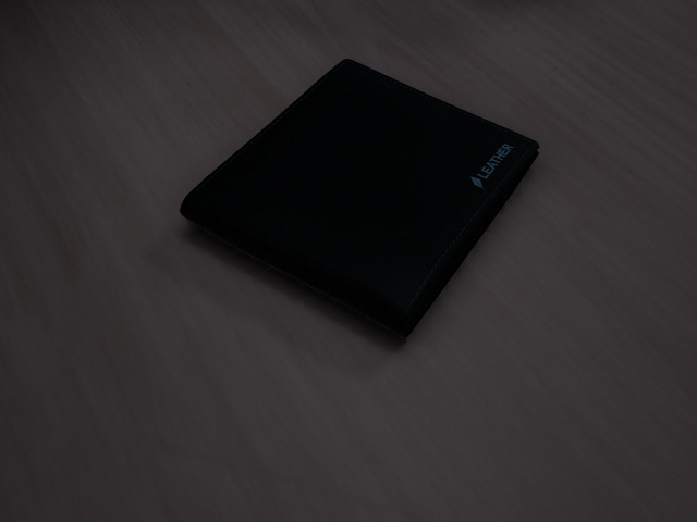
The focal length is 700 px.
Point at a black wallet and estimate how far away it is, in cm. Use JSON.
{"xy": [423, 174], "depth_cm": 27.2}
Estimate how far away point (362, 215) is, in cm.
25.7
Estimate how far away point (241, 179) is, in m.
0.268
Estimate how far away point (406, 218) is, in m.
0.256
